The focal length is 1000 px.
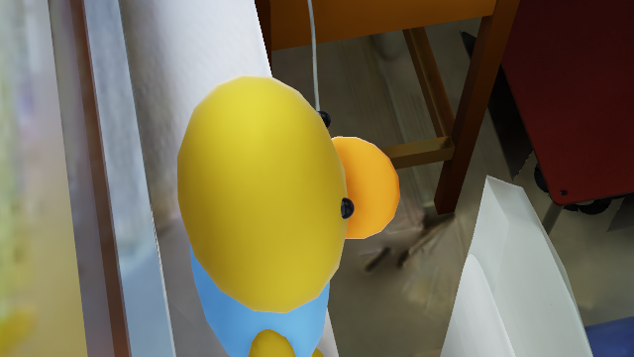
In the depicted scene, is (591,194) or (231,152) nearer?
(231,152)

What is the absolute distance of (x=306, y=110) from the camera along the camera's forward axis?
0.475m

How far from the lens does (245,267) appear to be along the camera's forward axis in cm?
45.2

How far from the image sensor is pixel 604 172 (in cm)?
153.7

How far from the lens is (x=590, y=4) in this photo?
1.696 metres

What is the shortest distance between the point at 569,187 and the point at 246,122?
45.11 inches

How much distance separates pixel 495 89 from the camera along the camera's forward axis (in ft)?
5.809

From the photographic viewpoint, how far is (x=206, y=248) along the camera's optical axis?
0.465 m

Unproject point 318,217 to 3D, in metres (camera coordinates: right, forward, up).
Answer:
(0.001, 0.453, -0.018)

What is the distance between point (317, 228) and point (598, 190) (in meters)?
1.150

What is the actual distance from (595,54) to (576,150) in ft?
0.632

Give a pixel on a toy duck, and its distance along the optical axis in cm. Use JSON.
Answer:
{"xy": [285, 209], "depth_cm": 44.4}

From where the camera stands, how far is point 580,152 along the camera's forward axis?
5.097 ft

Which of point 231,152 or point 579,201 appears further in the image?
point 579,201

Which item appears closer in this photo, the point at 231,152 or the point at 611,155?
the point at 231,152

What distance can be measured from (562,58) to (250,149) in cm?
128.1

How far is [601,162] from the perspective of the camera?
1.546 m

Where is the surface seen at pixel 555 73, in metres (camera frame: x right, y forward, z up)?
(0.386, 1.625, 0.169)
